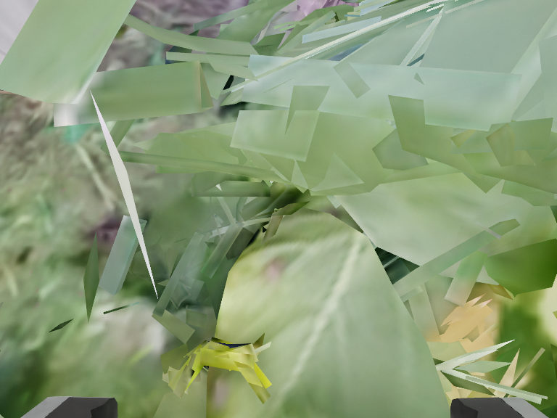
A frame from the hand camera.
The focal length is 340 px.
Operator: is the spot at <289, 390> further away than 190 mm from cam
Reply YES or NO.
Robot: NO
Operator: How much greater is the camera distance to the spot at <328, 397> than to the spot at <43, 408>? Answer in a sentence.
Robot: The depth offset of the spot at <328, 397> relative to the spot at <43, 408> is 61 mm.
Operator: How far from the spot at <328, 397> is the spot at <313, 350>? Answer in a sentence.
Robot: From the spot at <313, 350> to the spot at <328, 397> it is 21 mm.
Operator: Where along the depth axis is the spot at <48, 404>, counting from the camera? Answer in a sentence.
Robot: Measured from the camera, the spot at <48, 404> is 74 mm away.
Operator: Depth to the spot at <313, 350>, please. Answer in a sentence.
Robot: From where the picture was taken, the spot at <313, 350> is about 150 mm away.
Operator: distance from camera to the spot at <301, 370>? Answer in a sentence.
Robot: In this image, the depth of the spot at <301, 370> is roughly 148 mm.
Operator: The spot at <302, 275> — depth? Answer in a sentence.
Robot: The camera is separated from the spot at <302, 275> by 174 mm.
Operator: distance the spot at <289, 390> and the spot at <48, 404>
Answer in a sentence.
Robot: From the spot at <289, 390> to the spot at <48, 404> it is 97 mm.
